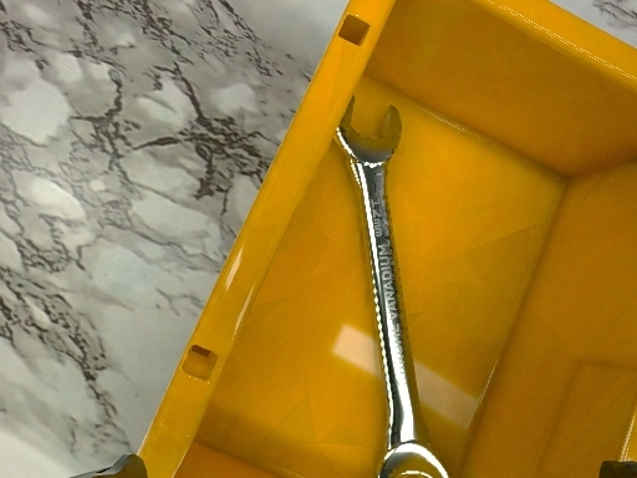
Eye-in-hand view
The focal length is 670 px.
[request] How far are the point at (286, 85) and the silver open-end wrench @ (404, 410) from each other?
A: 12.5 centimeters B: 6.2 centimeters
[reply] A: 12.5 centimeters
[request] What's the distance from my viewpoint to the silver open-end wrench @ (404, 410)?
A: 16.6 centimeters B: 33.4 centimeters C: 23.5 centimeters D: 11.7 centimeters
[reply] C: 23.5 centimeters
[request] please estimate depth for the point at (286, 85)
A: 53.6 centimeters B: 24.8 centimeters
[reply] B: 24.8 centimeters
